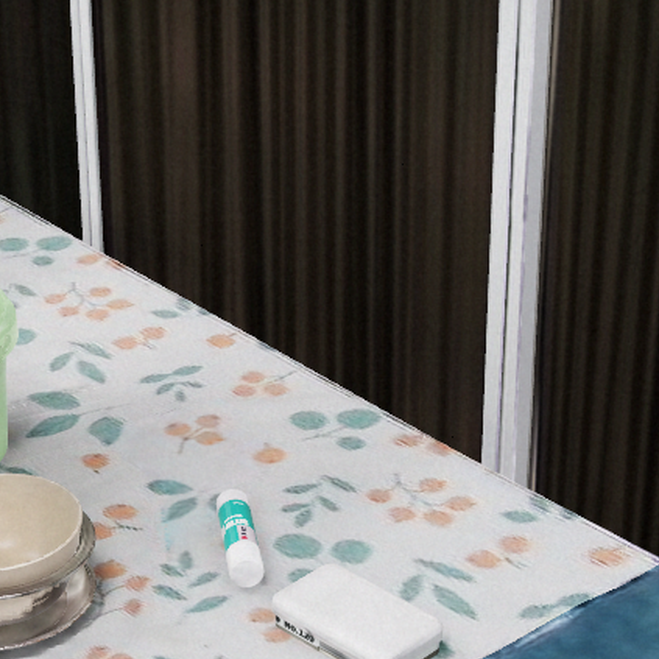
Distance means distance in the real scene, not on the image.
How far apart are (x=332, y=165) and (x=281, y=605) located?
0.50 metres

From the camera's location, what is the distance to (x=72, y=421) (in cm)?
162.5

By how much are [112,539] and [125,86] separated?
0.54 meters

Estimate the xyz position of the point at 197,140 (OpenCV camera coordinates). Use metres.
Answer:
(-0.119, -0.169, 1.833)

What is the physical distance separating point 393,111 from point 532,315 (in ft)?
0.67

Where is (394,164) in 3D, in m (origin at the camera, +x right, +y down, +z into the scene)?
(0.055, -0.138, 1.706)

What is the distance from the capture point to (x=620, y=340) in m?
1.58

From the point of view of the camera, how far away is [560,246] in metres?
1.63

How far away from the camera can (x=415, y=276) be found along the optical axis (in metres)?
1.74

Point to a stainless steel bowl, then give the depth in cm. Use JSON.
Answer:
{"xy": [7, 611], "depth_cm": 135.6}

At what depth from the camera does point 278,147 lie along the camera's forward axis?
1778 millimetres

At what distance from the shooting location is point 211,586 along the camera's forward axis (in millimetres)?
1426

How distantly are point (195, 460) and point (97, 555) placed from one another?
0.473 feet

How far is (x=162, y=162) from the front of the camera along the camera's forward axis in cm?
187.0

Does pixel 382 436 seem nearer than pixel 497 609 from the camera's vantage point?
No

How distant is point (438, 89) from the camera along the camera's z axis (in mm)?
1649

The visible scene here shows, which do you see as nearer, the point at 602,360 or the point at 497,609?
the point at 497,609

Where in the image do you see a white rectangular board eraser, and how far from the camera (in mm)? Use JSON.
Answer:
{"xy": [362, 633], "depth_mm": 1339}
